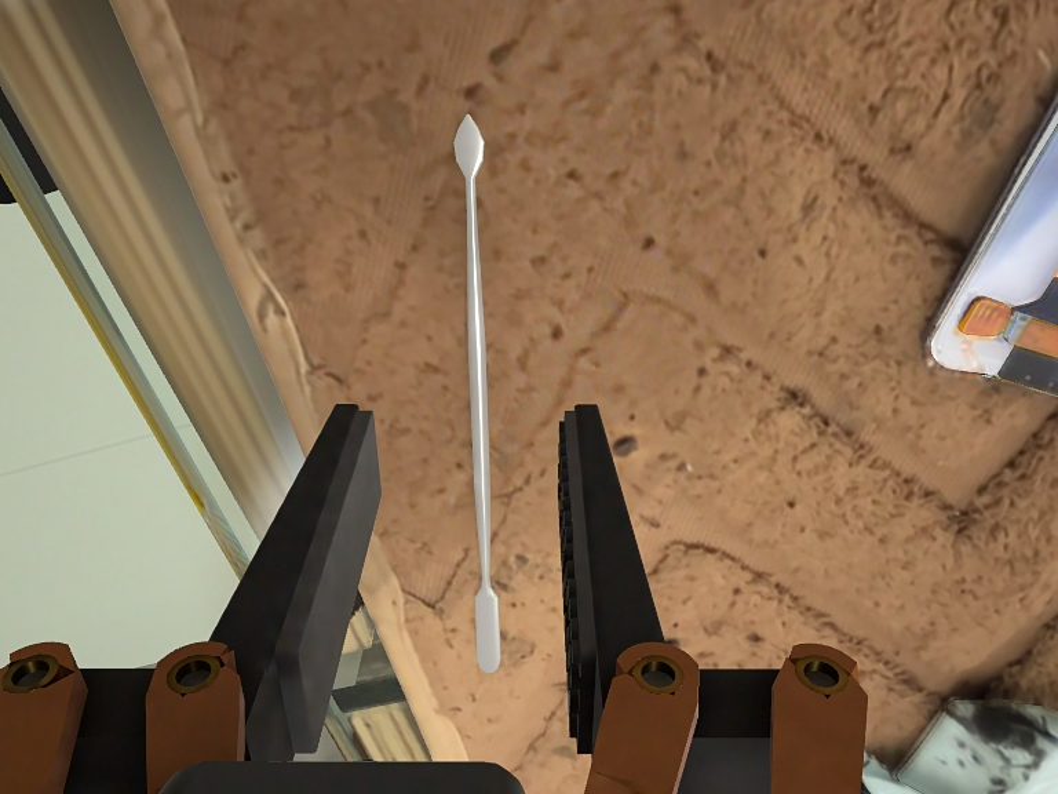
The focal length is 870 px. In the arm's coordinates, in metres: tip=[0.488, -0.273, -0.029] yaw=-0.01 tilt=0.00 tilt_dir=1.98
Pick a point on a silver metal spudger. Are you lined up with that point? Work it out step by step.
Silver metal spudger: pixel (486, 637)
Where the gripper would land: (480, 343)
Error right in the picture ≈ -0.001 m
Error up in the picture ≈ -0.100 m
Picture right, in the arm's axes = (cos(yaw), sin(yaw)) = (cos(-0.01), sin(-0.01)) = (1.000, -0.010)
Picture up, in the arm's axes = (-sin(yaw), cos(yaw)) = (0.010, 1.000)
Move = error right · picture right + error up · picture up = -0.001 · (1.000, -0.010) + (-0.100) · (0.010, 1.000) = (-0.002, -0.100) m
Target = tip + move = (0.488, -0.273) + (-0.002, -0.100) = (0.486, -0.373) m
Length of the move = √((-0.002)² + (-0.100)²) = 0.100 m
Lined up (within 0.02 m)? 0.100 ≥ 0.02, so no
